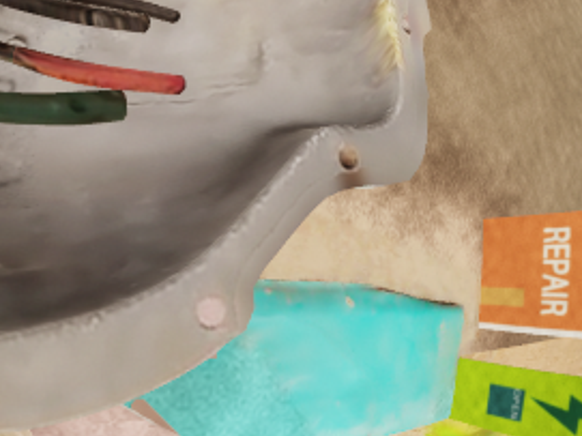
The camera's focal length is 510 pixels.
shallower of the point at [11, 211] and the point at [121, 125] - The point at [11, 211].
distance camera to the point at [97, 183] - 7.5 inches.
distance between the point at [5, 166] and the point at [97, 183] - 1.8 inches.
